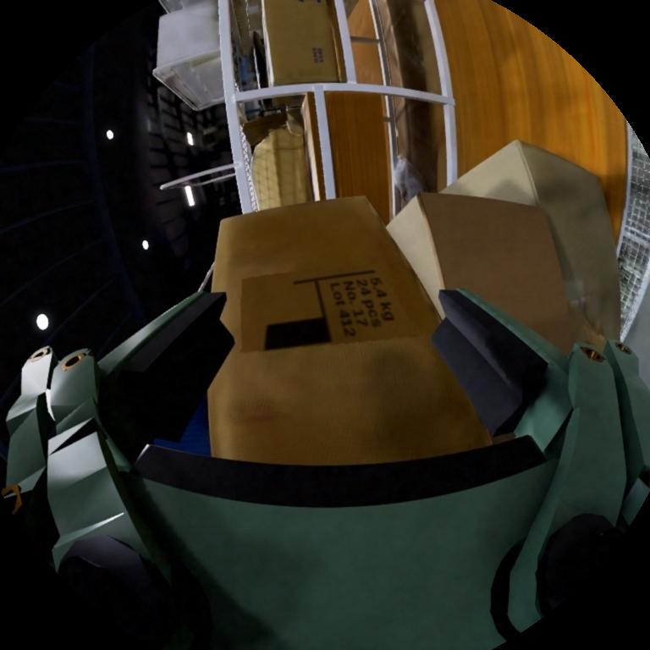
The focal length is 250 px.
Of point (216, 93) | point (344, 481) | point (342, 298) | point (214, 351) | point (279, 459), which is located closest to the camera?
point (344, 481)

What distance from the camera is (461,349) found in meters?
0.072

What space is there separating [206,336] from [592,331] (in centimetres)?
43.8

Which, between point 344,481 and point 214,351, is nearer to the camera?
point 344,481

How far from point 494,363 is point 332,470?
0.176ft

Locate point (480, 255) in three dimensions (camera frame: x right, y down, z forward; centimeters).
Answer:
(12.1, -5.4, 16.5)

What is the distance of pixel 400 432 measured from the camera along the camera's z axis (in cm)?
12.9

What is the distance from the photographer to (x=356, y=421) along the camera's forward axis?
134 millimetres

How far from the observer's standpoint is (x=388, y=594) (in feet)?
0.036

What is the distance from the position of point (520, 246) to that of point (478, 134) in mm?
585

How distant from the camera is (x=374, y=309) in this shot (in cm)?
17.4

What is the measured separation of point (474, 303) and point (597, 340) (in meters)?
0.384

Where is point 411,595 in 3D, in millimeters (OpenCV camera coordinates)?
(7, 21, 11)

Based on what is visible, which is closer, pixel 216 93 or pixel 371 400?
pixel 371 400

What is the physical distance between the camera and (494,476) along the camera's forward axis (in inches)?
0.78

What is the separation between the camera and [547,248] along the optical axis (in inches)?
7.00

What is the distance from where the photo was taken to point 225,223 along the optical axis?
0.240m

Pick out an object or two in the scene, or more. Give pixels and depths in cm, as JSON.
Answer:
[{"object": "plastic packaging", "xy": [404, 177], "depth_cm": 88.8}]
